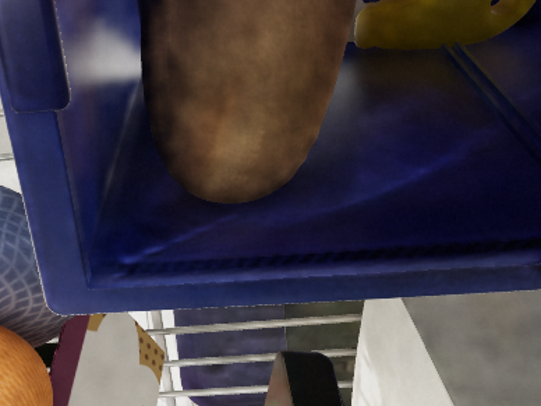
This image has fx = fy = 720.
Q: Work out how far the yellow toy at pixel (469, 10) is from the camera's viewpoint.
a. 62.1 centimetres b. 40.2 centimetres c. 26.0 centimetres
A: c. 26.0 centimetres
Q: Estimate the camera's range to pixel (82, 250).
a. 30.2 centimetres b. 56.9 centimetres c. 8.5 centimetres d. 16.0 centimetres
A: d. 16.0 centimetres
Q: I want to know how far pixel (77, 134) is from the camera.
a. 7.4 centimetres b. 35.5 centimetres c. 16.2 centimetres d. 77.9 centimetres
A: c. 16.2 centimetres
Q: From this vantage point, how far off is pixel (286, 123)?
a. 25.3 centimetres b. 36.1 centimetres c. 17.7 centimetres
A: c. 17.7 centimetres
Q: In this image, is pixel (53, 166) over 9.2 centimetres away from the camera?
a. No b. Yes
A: b. Yes
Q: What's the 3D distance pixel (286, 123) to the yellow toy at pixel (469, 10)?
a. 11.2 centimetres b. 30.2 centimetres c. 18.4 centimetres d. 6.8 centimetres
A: a. 11.2 centimetres
